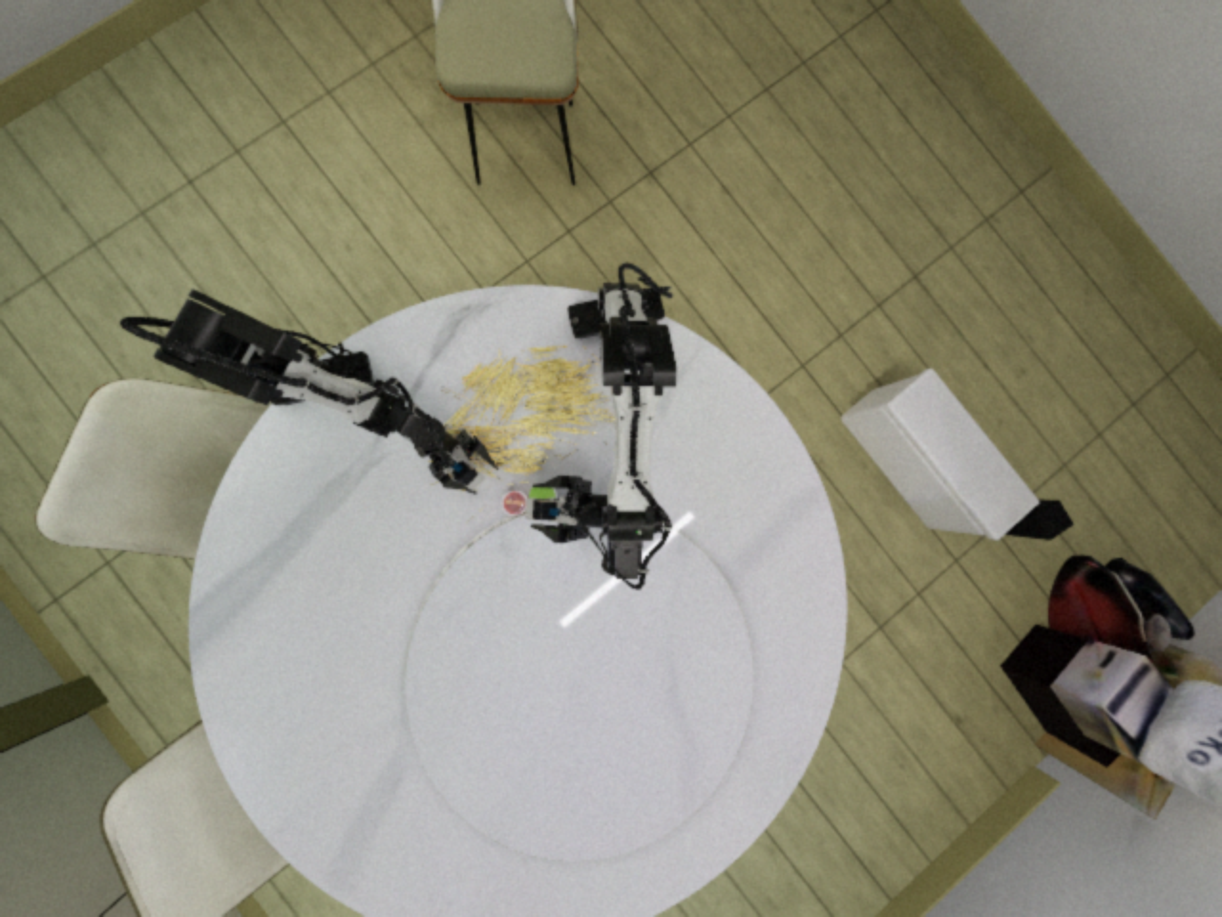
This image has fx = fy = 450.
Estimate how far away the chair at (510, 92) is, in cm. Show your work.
Physical span ≈ 38.2 cm
Edge pixels: (445, 92), (574, 92)
Span in the image = 574 − 445 = 129 px
Depth = focal length × physical span / span in the image = 450 × 38.2 / 129 = 133.3 cm
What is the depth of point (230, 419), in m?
1.04
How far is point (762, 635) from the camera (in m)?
0.95
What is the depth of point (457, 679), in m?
0.88
